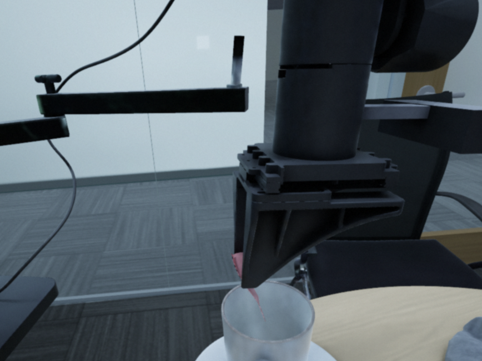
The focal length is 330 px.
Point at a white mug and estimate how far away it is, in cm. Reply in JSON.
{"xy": [276, 342], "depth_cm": 28.5}
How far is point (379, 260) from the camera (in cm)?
103.4
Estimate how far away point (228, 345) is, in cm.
32.2
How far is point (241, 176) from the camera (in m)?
0.25
